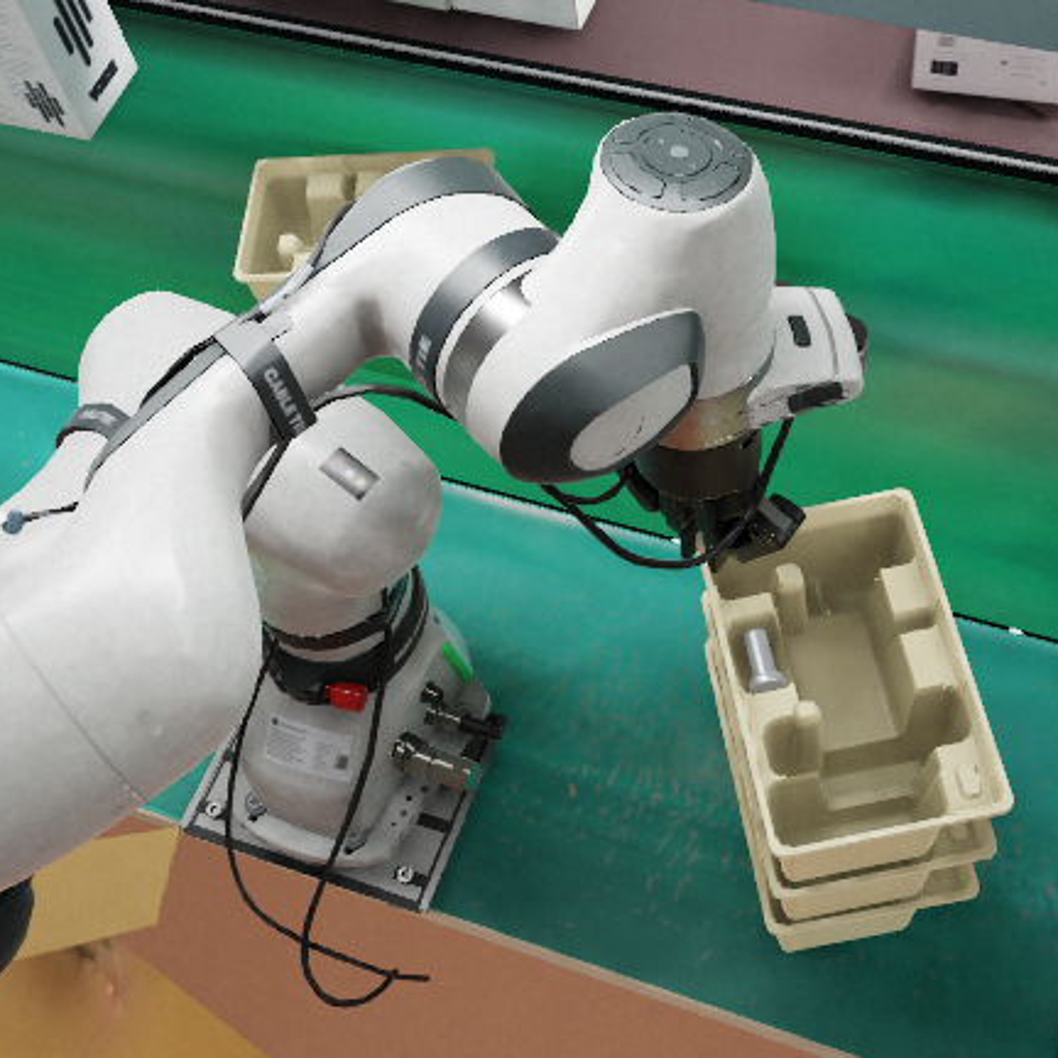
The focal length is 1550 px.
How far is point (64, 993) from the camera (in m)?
1.28
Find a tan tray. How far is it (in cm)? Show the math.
Location: (870, 731)
Edges: (739, 722), (962, 648)
Span in pixels = √((962 − 739)² + (722 − 648)²) = 235 px
Actual span ≈ 14.1 cm
Depth = focal length × actual span ÷ span in pixels = 1550 × 14.1 ÷ 235 = 93.0 cm
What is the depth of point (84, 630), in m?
0.62
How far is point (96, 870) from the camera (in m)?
1.15
